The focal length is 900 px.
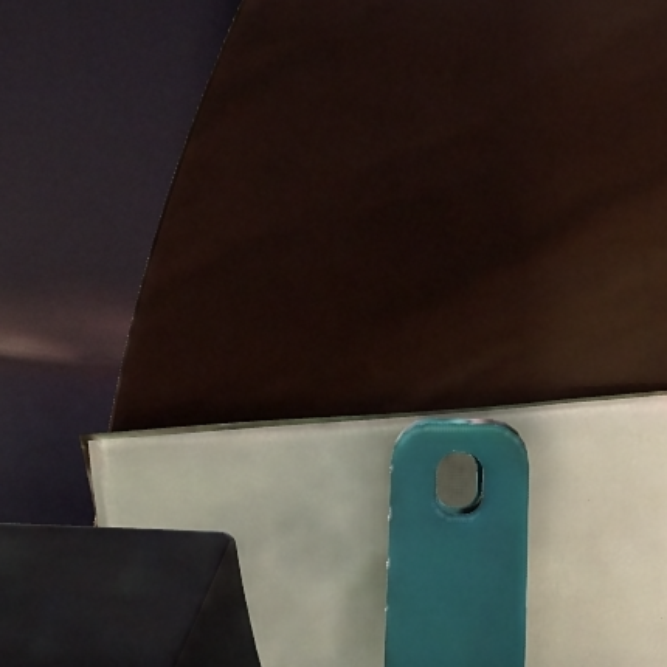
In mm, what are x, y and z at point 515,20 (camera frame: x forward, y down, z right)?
(159, -57, 33)

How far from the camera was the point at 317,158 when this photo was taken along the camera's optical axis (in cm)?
16.9

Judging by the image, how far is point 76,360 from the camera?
35.47 inches

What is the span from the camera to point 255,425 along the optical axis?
178mm

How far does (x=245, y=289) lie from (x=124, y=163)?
0.719m

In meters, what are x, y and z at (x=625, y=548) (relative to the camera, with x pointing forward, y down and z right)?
(0.175, 0.043, 0.058)

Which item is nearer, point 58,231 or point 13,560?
point 13,560

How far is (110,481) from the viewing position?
0.184 meters

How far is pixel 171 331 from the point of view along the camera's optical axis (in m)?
0.179

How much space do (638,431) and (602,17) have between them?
78mm

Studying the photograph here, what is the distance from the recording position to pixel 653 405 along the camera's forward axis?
169 mm

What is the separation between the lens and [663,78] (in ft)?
0.520

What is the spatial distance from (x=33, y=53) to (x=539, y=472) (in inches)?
30.93

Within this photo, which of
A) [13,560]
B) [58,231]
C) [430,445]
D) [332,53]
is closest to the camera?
[13,560]

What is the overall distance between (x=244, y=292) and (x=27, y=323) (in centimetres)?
76.9

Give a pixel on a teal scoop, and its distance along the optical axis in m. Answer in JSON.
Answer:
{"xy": [453, 638], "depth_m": 0.140}

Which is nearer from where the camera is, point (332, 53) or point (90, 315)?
point (332, 53)

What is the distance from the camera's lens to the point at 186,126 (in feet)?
2.790
